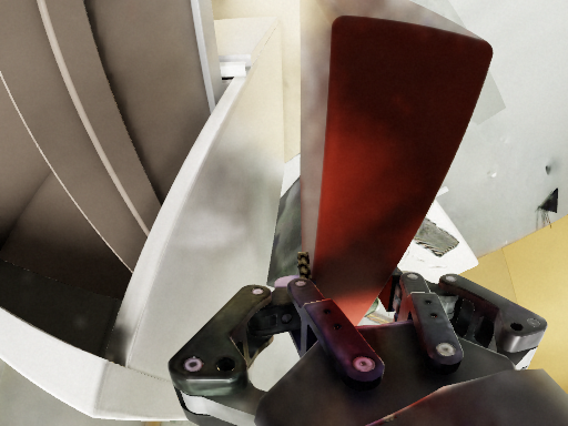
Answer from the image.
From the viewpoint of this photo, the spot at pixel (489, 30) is 1019 millimeters away.
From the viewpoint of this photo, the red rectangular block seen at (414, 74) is 52 millimeters away.
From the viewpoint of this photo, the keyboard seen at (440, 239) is 1288 millimeters away.
